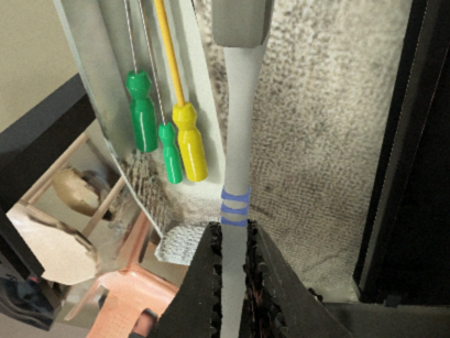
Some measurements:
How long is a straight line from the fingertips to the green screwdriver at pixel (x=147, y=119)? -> 19.9 cm
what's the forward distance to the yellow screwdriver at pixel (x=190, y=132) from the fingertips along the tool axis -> 17.3 cm
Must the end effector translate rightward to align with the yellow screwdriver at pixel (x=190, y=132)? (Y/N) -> N
